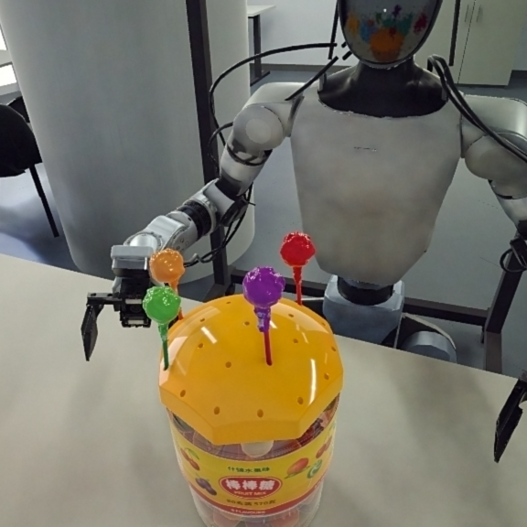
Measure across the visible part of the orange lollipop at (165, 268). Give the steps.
Physical span ≈ 2.7 cm
Opposite edges: (162, 282), (171, 249)
Apparent span = sqrt((171 - 162)^2 + (282 - 249)^2) = 34 px
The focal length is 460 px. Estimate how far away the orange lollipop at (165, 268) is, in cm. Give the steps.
Distance from the camera = focal length * physical span / apparent span = 460 * 2.7 / 34 = 36.5 cm
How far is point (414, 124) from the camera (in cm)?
52.3
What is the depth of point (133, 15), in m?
1.500
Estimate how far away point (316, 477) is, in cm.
37.8
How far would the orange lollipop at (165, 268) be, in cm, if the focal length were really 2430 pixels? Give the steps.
Distance from the camera = focal length * physical span / apparent span = 2430 * 2.7 / 34 = 193.0 cm
